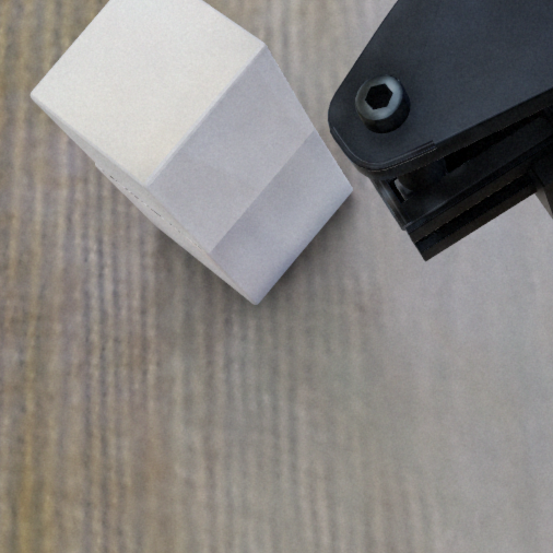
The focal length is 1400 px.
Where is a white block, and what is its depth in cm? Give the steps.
Location: (176, 57)
Edge pixels: (88, 25), (270, 180)
Size in the image = sqrt((270 - 88)**2 + (180 - 25)**2) = 239 px
True size ~ 4.0 cm
Distance = focal length * true size / size in the image = 1400 * 4.0 / 239 = 23.4 cm
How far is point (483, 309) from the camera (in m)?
0.255
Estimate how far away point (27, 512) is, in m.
0.269
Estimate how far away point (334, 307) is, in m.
0.264
